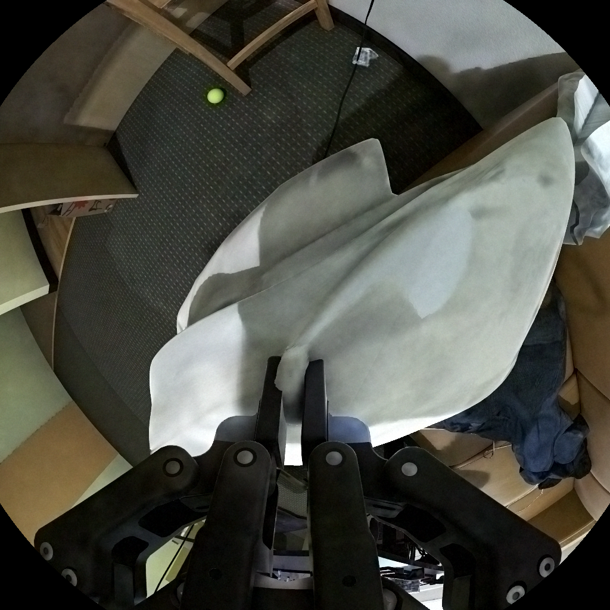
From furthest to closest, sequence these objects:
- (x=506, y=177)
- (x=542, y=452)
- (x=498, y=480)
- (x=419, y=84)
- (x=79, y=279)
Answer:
(x=79, y=279) → (x=419, y=84) → (x=498, y=480) → (x=542, y=452) → (x=506, y=177)

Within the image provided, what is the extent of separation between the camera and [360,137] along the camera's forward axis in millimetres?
707

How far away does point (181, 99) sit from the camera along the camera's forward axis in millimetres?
746

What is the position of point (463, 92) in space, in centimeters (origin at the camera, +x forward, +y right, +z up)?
(45.4, 48.0, 64.4)

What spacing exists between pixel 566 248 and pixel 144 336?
1718 millimetres

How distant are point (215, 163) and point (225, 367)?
0.98 metres

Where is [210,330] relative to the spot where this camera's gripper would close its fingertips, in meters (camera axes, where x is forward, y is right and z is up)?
(0.010, -0.039, 0.017)

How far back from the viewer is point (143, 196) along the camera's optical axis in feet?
3.08

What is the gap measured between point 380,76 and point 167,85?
95.1 centimetres

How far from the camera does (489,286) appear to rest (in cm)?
8.6

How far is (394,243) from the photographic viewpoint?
3.19 inches

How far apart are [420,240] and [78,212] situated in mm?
1388

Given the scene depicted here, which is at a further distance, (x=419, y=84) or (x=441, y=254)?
(x=419, y=84)

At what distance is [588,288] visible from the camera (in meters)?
0.25

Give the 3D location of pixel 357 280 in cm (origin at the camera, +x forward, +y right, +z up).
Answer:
(8.6, 1.8, 0.9)

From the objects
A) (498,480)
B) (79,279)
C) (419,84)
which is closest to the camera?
(498,480)

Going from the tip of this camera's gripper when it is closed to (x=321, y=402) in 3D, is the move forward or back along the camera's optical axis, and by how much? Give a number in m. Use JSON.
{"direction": "back", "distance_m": 0.027}

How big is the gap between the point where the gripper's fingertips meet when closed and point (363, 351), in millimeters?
29

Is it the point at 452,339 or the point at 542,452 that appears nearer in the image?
the point at 452,339

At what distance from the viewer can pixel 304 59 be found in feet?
2.04

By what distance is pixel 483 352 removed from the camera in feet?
0.36

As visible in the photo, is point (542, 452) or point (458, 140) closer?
point (542, 452)

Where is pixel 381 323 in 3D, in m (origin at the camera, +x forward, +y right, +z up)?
(0.091, 0.029, -0.007)

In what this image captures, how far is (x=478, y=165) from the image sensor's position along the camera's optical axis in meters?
0.07

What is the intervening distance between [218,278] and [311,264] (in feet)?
0.24

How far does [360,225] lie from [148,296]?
4.344ft

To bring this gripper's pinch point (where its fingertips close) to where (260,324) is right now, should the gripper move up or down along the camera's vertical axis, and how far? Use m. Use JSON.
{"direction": "up", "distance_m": 0.020}
